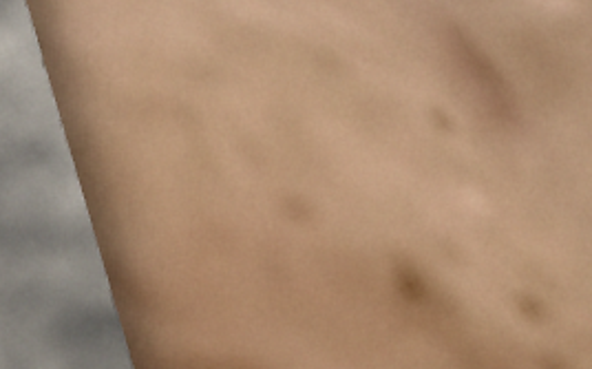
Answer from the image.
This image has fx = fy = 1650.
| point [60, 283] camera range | 19 centimeters |
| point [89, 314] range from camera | 19 centimeters |
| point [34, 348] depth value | 19 centimeters |
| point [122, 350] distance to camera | 19 centimeters |
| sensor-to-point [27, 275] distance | 19 centimeters |
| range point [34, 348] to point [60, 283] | 1 centimeter |
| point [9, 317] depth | 19 centimeters |
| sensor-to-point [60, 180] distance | 20 centimeters |
